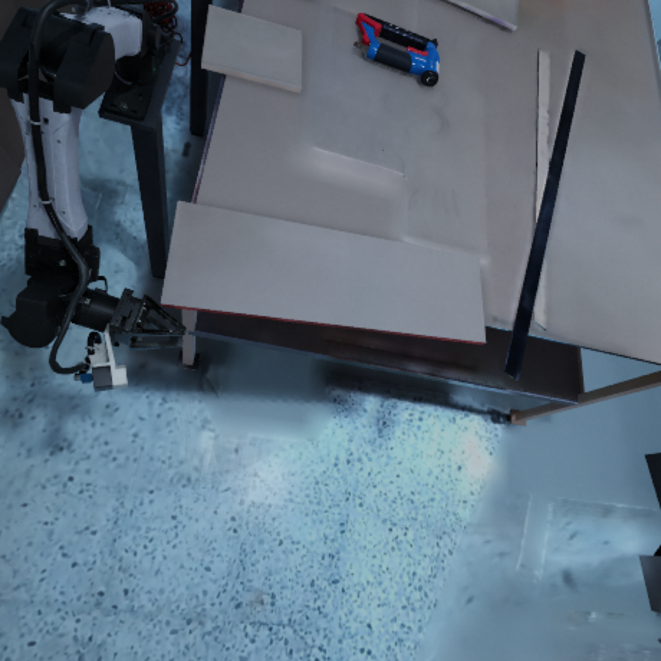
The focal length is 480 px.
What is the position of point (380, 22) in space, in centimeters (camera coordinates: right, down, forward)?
(11.8, -72.8, 114.2)

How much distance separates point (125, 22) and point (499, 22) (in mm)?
1020

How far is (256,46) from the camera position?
1024 millimetres

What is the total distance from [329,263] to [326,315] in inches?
4.13

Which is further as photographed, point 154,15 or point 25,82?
point 154,15

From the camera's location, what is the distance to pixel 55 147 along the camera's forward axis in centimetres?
56.8

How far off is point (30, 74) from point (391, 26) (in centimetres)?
91.0

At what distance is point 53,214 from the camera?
0.612m

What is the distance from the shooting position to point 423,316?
3.007 feet

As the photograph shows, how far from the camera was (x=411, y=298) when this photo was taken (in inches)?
36.35

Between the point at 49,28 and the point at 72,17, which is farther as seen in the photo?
the point at 72,17

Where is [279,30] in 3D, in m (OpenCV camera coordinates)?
(-0.110, -0.653, 1.058)

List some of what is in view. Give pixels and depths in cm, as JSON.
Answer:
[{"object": "light grey strip", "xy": [543, 89], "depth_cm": 126.9}, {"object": "small light grey panel", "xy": [252, 46], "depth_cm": 102.1}, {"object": "long thin black strip", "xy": [574, 78], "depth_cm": 132.2}]

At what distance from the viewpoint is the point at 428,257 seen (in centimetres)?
96.7

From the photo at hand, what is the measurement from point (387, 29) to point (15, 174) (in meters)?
1.283

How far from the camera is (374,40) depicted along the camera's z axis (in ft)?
3.655

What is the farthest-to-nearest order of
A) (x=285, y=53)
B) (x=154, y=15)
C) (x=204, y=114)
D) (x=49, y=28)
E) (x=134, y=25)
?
(x=154, y=15)
(x=204, y=114)
(x=285, y=53)
(x=134, y=25)
(x=49, y=28)

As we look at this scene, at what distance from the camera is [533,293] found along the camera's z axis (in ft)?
3.345
